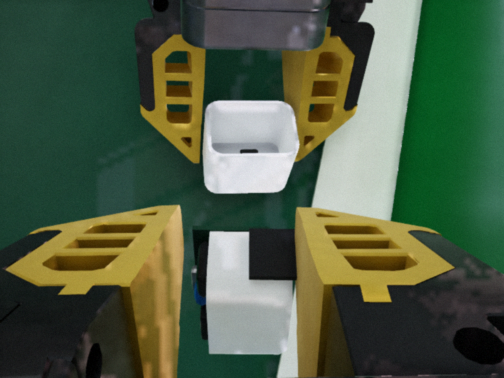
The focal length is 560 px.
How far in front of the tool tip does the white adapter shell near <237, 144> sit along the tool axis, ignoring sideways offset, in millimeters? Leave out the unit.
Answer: 128
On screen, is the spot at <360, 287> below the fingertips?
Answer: Yep
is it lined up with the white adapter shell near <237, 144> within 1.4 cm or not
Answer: Nope
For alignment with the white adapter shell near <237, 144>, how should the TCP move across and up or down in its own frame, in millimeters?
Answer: left by 3; down by 34
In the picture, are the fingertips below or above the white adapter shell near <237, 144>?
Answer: Below
